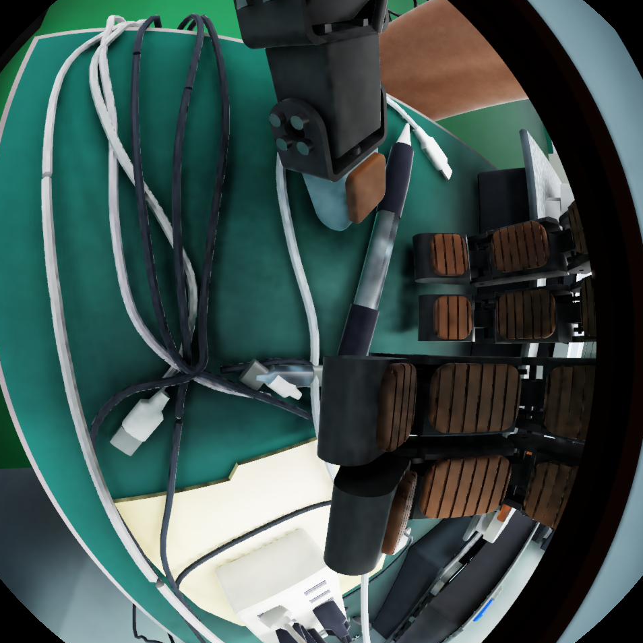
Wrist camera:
Input: Need to know the nearer one: the black cord seen at (181, 279) or the dark pen seen at (401, 180).
Output: the black cord
Input: How far back from the lens is the point at (264, 347)?
Output: ~9.0cm
Input: Compute the norm of the vector from the dark pen seen at (401, 180) to the black cord seen at (181, 279).
Output: ~8.6cm
Input: What's the range from the camera to the white cable seen at (280, 173)?
Output: ~7.9cm
Input: Out of the point at (513, 211) and the point at (261, 406), which one is the farther away?
Output: the point at (513, 211)
